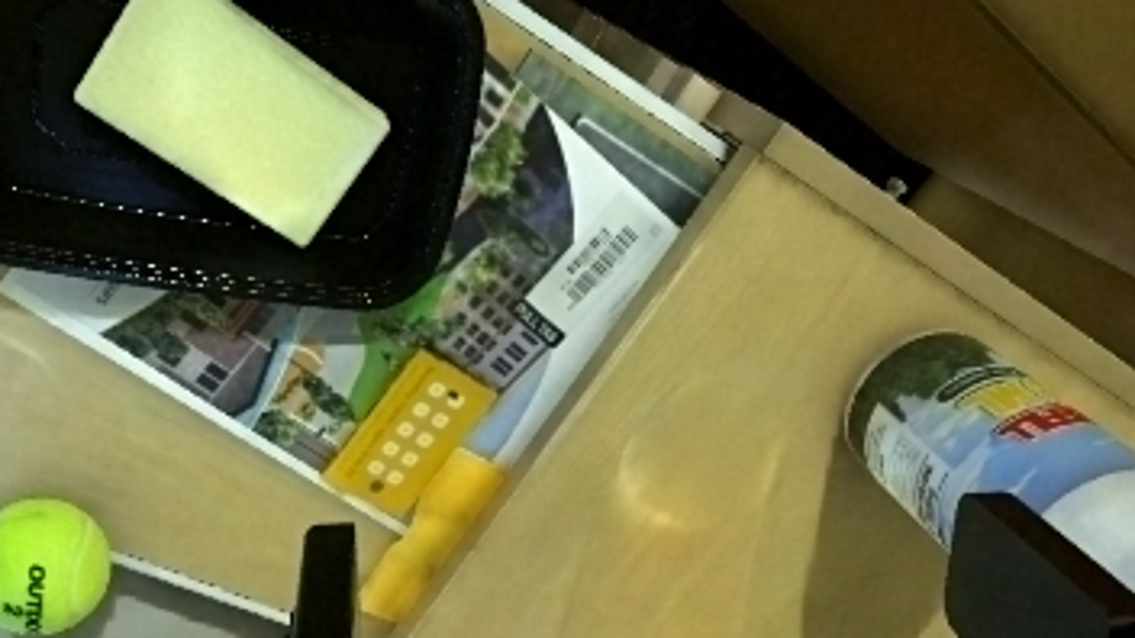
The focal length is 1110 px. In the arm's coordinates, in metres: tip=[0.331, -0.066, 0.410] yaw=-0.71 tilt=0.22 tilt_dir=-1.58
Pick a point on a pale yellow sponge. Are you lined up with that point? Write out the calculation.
Pale yellow sponge: at (233, 117)
Going straight down, the gripper lands at: (364, 55)
Gap right in the picture ≈ -0.059 m
Gap up in the picture ≈ -0.017 m
Picture right, in the arm's axes = (cos(yaw), sin(yaw)) = (cos(-0.71), sin(-0.71)) = (0.758, -0.652)
Picture up, in the arm's axes = (-sin(yaw), cos(yaw)) = (0.652, 0.758)
Move = gap right × picture right + gap up × picture up = -0.059 × (0.758, -0.652) + (-0.017) × (0.652, 0.758) = (-0.056, 0.026) m
New position = tip + move = (0.331, -0.066) + (-0.056, 0.026) = (0.275, -0.040) m
Distance to move = √((-0.056)² + 0.026²) = 0.062 m
Lined up (within 0.02 m)? 0.062 ≥ 0.02, so no
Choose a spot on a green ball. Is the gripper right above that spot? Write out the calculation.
Green ball: at (20, 588)
Going straight down, the gripper lands at: (364, 55)
Gap right in the picture ≈ -0.182 m
Gap up in the picture ≈ -0.217 m
Picture right, in the arm's axes = (cos(yaw), sin(yaw)) = (cos(-0.71), sin(-0.71)) = (0.758, -0.652)
Picture up, in the arm's axes = (-sin(yaw), cos(yaw)) = (0.652, 0.758)
Move = gap right × picture right + gap up × picture up = -0.182 × (0.758, -0.652) + (-0.217) × (0.652, 0.758) = (-0.279, -0.046) m
New position = tip + move = (0.331, -0.066) + (-0.279, -0.046) = (0.052, -0.112) m
Distance to move = √((-0.279)² + (-0.046)²) = 0.283 m
Lined up (within 0.02 m)? 0.283 ≥ 0.02, so no
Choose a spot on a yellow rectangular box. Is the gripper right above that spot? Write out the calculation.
Yellow rectangular box: at (440, 414)
Going straight down, the gripper lands at: (364, 55)
Gap right in the picture ≈ 0.027 m
Gap up in the picture ≈ -0.180 m
Picture right, in the arm's axes = (cos(yaw), sin(yaw)) = (cos(-0.71), sin(-0.71)) = (0.758, -0.652)
Picture up, in the arm's axes = (-sin(yaw), cos(yaw)) = (0.652, 0.758)
Move = gap right × picture right + gap up × picture up = 0.027 × (0.758, -0.652) + (-0.180) × (0.652, 0.758) = (-0.097, -0.154) m
New position = tip + move = (0.331, -0.066) + (-0.097, -0.154) = (0.234, -0.220) m
Distance to move = √((-0.097)² + (-0.154)²) = 0.182 m
Lined up (within 0.02 m)? 0.182 ≥ 0.02, so no
